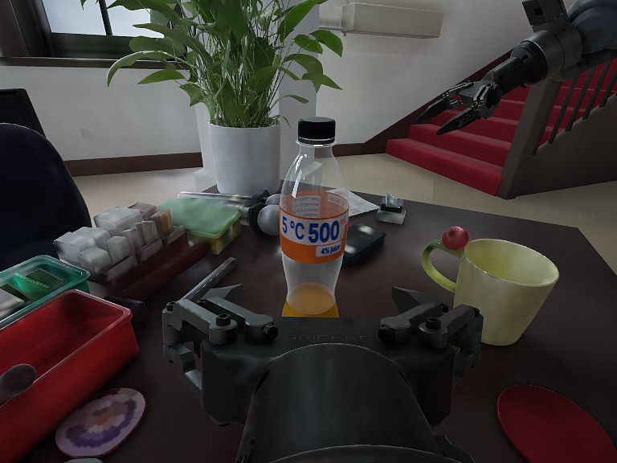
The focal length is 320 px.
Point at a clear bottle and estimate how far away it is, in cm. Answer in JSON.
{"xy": [317, 218], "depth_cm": 26.2}
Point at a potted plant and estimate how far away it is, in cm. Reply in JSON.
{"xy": [255, 164], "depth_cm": 68.0}
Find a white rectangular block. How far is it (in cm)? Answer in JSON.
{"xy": [91, 261], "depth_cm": 37.9}
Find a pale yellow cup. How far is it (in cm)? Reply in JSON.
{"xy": [504, 309], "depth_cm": 33.1}
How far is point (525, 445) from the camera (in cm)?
26.5
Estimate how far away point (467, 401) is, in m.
0.30
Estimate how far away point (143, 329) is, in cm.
37.4
